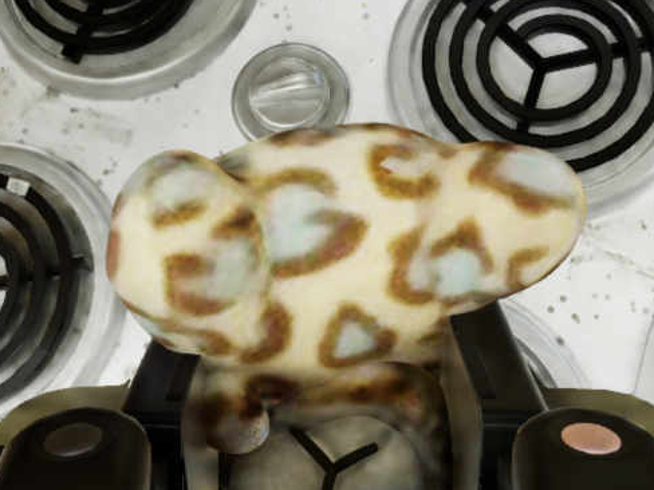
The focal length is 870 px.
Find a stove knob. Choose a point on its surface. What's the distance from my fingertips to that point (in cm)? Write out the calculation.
Where the fingertips would meet: at (331, 347), depth ≈ 11.7 cm
Stove knob: at (304, 93), depth ≈ 37.3 cm
Ahead = object depth − fingertip depth = 37.3 − 11.7 = 25.6 cm
Right of the fingertips ≈ -1.3 cm
Down from the fingertips ≈ -5.5 cm
Total distance = √(ahead² + right² + down²) = √(25.6² + (-1.3)² + (-5.5)²) = 26.2 cm
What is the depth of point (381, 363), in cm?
9.9
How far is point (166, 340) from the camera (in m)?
0.087
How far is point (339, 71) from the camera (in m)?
0.386
